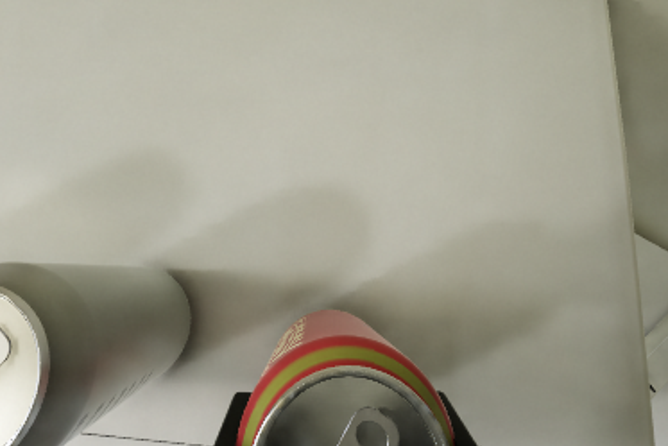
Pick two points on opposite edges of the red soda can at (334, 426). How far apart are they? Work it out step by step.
True size: about 6.1 cm
Edges: (240, 426), (451, 426)
Size in pixels = 451 - 240 = 211 px
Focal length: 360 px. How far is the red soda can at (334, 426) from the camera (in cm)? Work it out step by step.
Distance = focal length * true size / size in pixels = 360 * 6.1 / 211 = 10.4 cm
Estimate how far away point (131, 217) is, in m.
0.228
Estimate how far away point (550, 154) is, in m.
0.249
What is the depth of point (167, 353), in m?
0.178
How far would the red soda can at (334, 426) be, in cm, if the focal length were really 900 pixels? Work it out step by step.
Distance = focal length * true size / size in pixels = 900 * 6.1 / 211 = 26.0 cm
